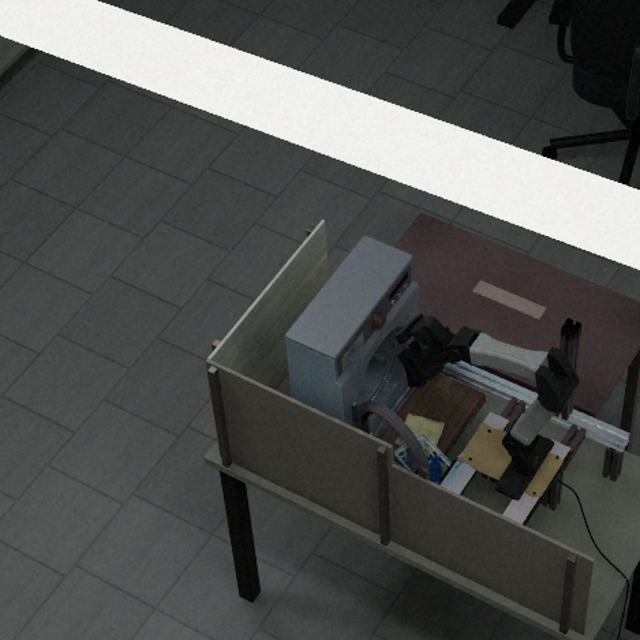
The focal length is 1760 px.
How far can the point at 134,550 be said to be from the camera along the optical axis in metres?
5.436

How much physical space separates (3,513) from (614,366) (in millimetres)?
1995

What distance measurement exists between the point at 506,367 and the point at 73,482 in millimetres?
1986

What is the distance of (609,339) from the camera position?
4.937 meters

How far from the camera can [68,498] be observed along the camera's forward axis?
5.573 meters

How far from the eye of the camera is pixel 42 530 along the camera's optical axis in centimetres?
550.1

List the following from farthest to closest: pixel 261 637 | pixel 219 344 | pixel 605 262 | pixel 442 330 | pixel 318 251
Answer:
pixel 605 262
pixel 261 637
pixel 318 251
pixel 219 344
pixel 442 330

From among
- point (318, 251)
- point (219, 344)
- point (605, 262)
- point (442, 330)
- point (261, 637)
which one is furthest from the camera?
point (605, 262)

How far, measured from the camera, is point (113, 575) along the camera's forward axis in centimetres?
538.2

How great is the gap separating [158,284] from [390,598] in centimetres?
150.0

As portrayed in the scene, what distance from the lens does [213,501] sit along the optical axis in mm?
5539

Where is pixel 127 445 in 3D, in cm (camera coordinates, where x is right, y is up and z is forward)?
(-62.3, -40.6, 569.6)

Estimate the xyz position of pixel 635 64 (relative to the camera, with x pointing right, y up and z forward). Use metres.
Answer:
(1.028, 0.832, 5.731)

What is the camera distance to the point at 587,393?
4.818 metres

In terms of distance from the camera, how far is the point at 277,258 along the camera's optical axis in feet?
20.302

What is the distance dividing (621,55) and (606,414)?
1178 mm

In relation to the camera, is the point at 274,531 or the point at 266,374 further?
the point at 274,531

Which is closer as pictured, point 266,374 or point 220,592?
point 266,374

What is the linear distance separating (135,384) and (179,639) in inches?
38.85

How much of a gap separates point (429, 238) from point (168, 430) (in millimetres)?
1136

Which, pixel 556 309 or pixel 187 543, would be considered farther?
pixel 187 543

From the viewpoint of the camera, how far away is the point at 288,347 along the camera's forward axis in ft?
13.907

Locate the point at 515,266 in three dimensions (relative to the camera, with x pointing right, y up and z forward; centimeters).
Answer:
(56.9, 15.5, 512.8)
